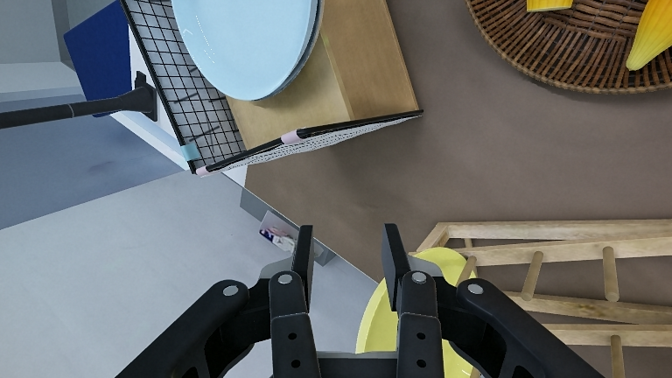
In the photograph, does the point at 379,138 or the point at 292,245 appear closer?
the point at 379,138

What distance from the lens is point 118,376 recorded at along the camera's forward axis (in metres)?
0.091

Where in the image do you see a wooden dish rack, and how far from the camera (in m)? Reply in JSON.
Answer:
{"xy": [605, 240], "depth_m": 0.325}

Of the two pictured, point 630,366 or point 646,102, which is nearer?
point 646,102

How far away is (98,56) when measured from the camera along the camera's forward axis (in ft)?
4.742

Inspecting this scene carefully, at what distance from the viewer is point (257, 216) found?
155.0cm

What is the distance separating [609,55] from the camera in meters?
0.313

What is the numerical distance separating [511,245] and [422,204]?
0.441 ft

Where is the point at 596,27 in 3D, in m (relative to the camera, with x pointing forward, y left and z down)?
(0.311, -0.233, -0.144)

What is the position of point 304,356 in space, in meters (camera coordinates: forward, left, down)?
(0.092, 0.008, 0.044)

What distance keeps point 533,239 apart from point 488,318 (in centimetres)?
34.7

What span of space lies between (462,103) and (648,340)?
297 mm

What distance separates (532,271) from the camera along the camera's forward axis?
0.314 meters

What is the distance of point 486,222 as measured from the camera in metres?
0.427

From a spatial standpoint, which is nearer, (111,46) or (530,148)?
(530,148)

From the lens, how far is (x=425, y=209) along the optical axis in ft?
1.545

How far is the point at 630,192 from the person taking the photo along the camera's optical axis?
0.342 m

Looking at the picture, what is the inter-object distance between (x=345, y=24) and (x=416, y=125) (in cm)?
15.5
